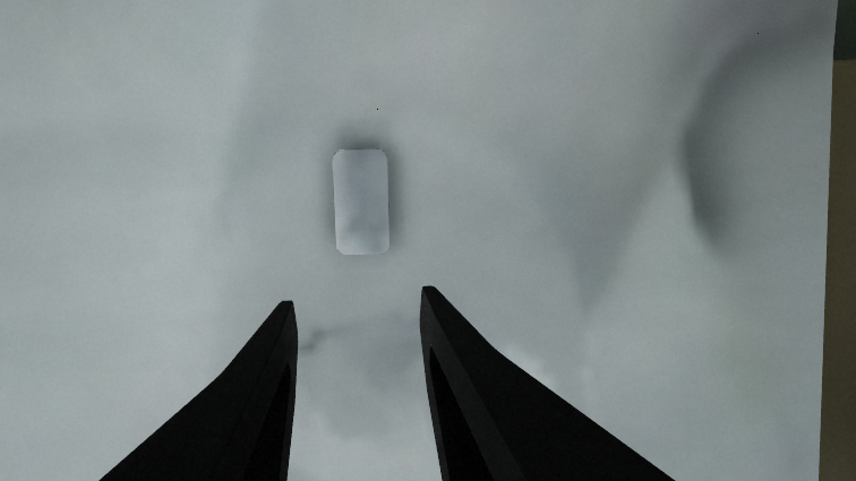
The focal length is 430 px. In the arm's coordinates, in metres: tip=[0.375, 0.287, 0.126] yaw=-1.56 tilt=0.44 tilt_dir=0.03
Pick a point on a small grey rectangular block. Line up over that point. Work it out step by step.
Small grey rectangular block: at (364, 190)
Going straight down, the gripper lands at: (358, 263)
Error right in the picture ≈ 0.003 m
Error up in the picture ≈ 0.028 m
Picture right, in the arm's axes = (cos(yaw), sin(yaw)) = (cos(-1.56), sin(-1.56)) = (0.011, -1.000)
Picture up, in the arm's axes = (-sin(yaw), cos(yaw)) = (1.000, 0.011)
Move = error right × picture right + error up × picture up = 0.003 × (0.011, -1.000) + 0.028 × (1.000, 0.011) = (0.028, -0.003) m
Target = tip + move = (0.375, 0.287) + (0.028, -0.003) = (0.403, 0.284) m
Length of the move = √(0.028² + (-0.003)²) = 0.028 m
Lined up already (within 0.02 m)? 0.028 ≥ 0.02, so no
